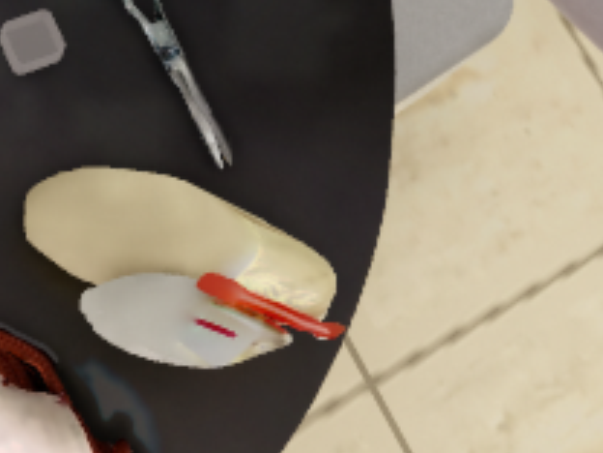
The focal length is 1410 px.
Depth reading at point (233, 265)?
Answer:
739 mm
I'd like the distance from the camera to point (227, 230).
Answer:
753 mm
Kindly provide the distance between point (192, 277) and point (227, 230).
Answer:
37 mm
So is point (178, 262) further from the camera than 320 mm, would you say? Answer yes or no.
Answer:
yes
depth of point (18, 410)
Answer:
722 mm
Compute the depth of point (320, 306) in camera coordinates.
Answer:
747 mm
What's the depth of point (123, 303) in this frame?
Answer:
712 mm
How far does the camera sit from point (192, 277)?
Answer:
731 mm
